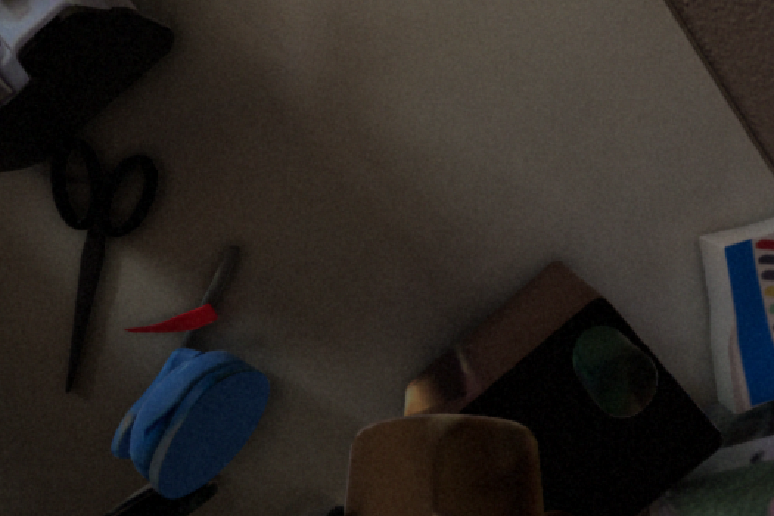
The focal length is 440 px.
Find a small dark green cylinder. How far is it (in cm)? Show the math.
Pixel: (616, 391)
Opposite edges: (589, 395), (636, 348)
Apparent size = √((636 - 589)² + (395 - 348)²) = 66 px
True size ≈ 3.2 cm
Distance = focal length × true size / apparent size = 440 × 3.2 / 66 = 21.3 cm
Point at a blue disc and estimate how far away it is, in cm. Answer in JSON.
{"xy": [192, 412], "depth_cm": 25.3}
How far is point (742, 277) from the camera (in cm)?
31.1
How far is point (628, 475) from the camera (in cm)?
26.7
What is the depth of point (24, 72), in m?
0.215
